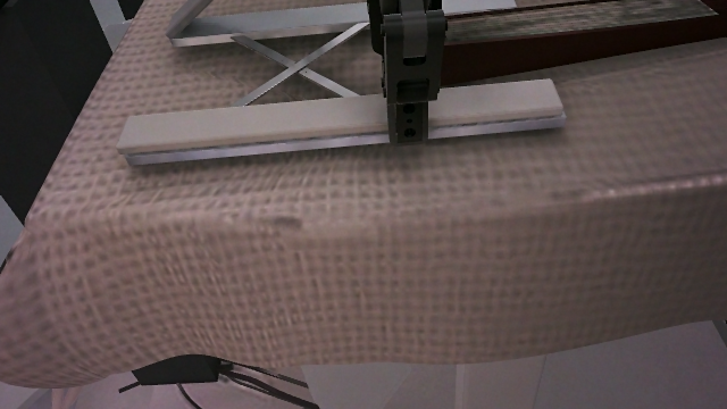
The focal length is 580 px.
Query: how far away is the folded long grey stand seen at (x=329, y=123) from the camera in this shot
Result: ~33.4 cm
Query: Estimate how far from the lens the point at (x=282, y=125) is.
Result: ~33.6 cm
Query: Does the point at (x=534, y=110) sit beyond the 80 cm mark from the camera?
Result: no
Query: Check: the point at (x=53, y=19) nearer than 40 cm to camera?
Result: no
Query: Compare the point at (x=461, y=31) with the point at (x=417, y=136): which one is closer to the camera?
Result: the point at (x=417, y=136)
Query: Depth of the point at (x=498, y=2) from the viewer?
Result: ~43.2 cm
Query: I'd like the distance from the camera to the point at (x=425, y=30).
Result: ~23.4 cm
